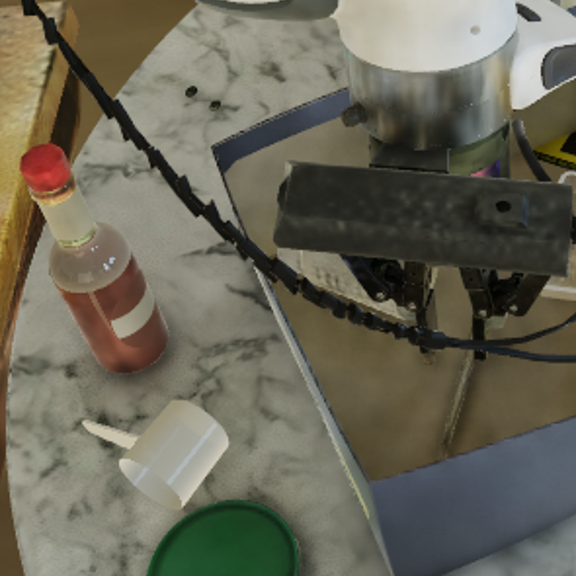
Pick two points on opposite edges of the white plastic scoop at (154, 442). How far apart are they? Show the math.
Real size ≈ 6.0 cm
Endpoints: (123, 474), (193, 404)
Apparent size = √((193 − 123)² + (474 − 404)²) = 99 px
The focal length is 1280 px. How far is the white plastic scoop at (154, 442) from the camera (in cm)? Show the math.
Depth = focal length × real size ÷ apparent size = 1280 × 6.0 ÷ 99 = 77.6 cm
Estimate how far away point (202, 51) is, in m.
1.03
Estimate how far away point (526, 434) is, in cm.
62.9
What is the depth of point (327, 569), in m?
0.72
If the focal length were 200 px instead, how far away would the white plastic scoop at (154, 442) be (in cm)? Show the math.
Depth = focal length × real size ÷ apparent size = 200 × 6.0 ÷ 99 = 12.1 cm
